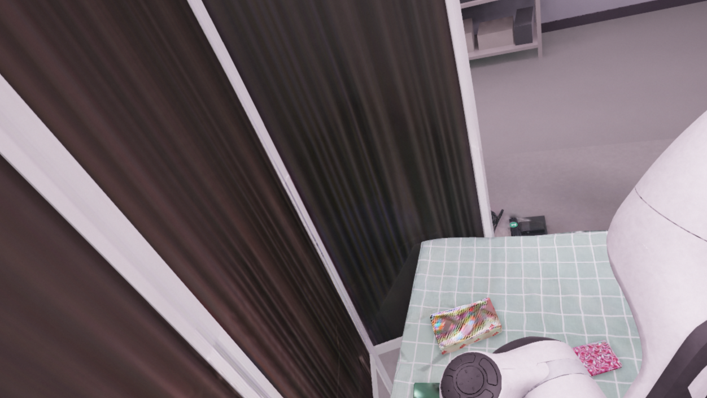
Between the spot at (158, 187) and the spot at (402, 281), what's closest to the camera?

The spot at (158, 187)

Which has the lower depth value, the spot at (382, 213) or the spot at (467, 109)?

The spot at (467, 109)

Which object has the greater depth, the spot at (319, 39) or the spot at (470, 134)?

The spot at (470, 134)

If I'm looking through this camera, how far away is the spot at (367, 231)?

116.9 centimeters

